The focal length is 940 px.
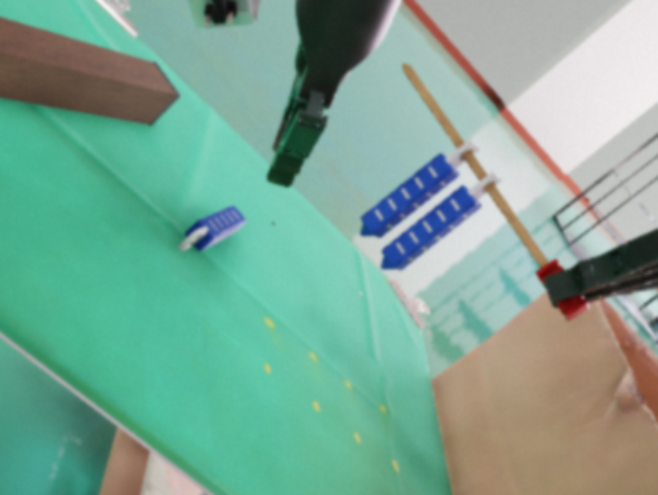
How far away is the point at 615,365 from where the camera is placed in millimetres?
868

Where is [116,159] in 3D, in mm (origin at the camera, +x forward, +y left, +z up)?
(814, 183, 75)

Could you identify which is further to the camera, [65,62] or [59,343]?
[65,62]

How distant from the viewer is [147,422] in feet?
1.930

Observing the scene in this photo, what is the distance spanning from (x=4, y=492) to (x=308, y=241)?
0.691 meters

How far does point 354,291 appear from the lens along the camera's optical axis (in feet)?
3.529

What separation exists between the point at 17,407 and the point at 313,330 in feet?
2.775

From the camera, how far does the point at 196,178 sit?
926 millimetres

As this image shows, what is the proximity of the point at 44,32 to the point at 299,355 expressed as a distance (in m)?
0.343

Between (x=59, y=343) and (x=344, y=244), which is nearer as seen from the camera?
(x=59, y=343)

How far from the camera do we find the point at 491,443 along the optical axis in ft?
3.043

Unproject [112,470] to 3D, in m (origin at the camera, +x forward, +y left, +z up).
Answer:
(1.599, 0.376, -0.387)

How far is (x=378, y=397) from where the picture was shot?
0.919m

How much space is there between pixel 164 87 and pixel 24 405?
87.0cm

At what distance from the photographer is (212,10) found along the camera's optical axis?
26.41 inches

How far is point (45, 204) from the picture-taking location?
26.44 inches

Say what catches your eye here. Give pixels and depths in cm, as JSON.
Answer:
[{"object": "bar", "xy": [548, 270], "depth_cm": 76.9}, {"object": "sleeve", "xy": [32, 77], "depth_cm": 73.1}, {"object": "blue block", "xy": [199, 234], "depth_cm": 78.9}]
